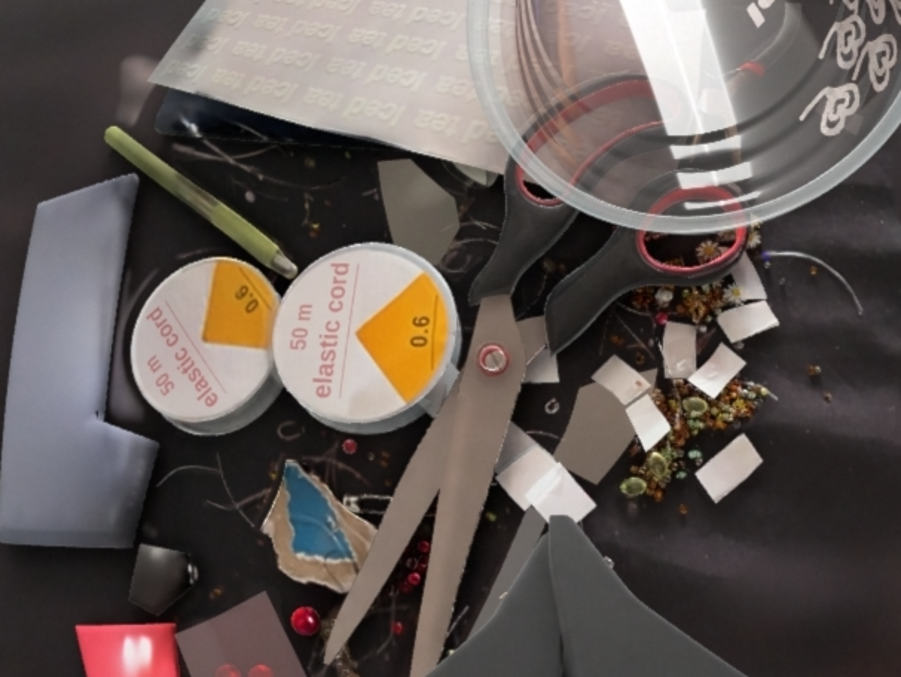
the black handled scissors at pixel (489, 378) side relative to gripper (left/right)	left
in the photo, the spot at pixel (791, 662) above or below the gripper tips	below
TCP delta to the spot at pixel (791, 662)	right 76mm / down 105mm / forward 68mm
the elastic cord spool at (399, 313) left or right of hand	left
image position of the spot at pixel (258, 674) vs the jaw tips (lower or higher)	lower
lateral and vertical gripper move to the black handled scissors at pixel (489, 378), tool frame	left 20mm / down 31mm
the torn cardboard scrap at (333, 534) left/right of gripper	left
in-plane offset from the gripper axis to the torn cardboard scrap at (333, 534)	left 70mm / down 75mm
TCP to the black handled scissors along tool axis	126mm
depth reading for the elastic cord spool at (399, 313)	239mm
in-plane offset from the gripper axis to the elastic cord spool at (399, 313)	left 51mm / down 13mm
